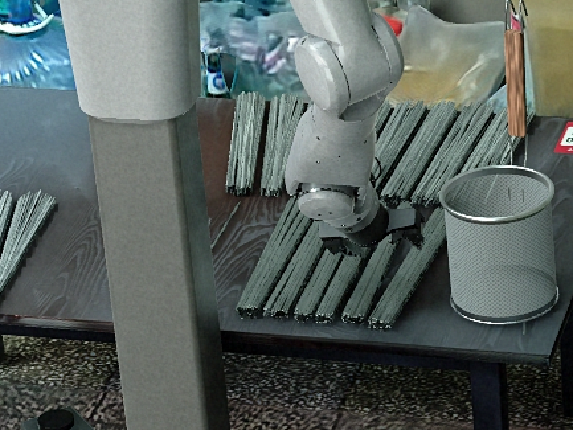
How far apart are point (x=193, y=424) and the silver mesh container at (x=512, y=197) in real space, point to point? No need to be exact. Roughly 0.5 m in a straight line.
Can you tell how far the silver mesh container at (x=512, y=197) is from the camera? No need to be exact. Roughly 4.2 m.
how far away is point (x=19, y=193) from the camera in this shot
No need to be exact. The camera is 4.6 m from point (x=19, y=193).
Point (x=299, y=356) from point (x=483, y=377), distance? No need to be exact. Just about 0.3 m.
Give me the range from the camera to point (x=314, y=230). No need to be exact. Approximately 4.4 m.
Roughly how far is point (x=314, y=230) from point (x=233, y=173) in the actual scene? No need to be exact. ~0.2 m
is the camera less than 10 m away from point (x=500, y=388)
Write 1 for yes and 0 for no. 1
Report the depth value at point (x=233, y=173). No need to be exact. Point (x=233, y=173) sits about 4.6 m away.
